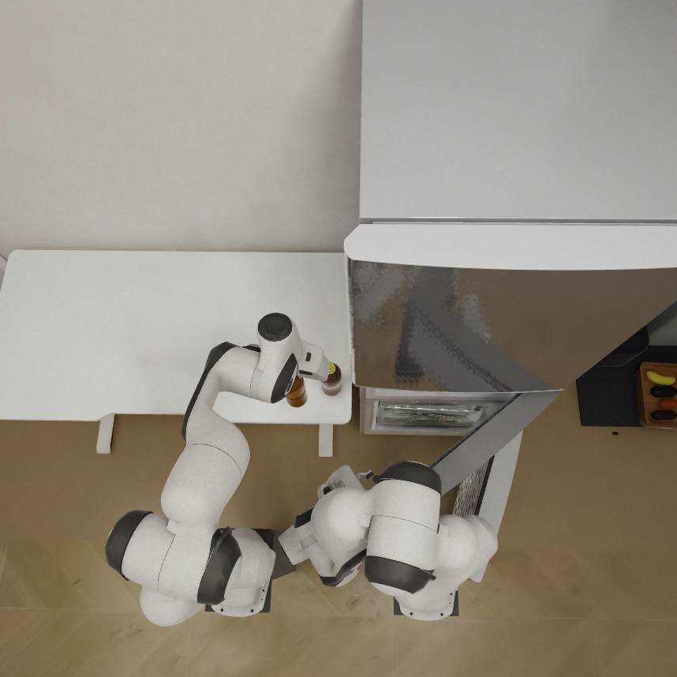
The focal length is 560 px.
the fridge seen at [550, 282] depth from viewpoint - 0.85 m.
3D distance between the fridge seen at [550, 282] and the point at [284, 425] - 1.79 m.
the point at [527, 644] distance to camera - 2.15 m.
